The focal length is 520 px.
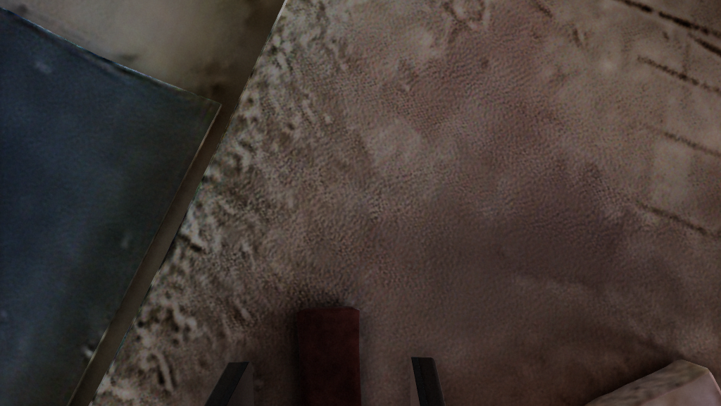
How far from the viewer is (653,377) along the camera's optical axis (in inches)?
6.40

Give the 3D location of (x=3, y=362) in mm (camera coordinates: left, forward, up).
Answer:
(131, 191, -58)

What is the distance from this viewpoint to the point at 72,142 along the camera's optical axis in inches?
7.82

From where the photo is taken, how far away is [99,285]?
19.4 centimetres

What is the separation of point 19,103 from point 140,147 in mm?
50

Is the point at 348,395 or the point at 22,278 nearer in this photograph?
the point at 348,395

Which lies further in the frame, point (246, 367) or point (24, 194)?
point (24, 194)

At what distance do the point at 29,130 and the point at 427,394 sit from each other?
0.18 m

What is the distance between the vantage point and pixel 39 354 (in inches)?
7.54

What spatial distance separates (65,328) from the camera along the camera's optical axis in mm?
192

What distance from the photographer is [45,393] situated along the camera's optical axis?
19.0 cm

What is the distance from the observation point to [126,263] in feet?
0.64

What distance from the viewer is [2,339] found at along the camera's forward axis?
0.630 feet

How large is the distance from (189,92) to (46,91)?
5.5cm

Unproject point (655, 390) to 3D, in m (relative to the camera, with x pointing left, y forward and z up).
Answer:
(-0.087, 0.154, -0.055)

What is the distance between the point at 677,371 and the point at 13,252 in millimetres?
232

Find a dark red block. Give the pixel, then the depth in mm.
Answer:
(338,330), 158 mm
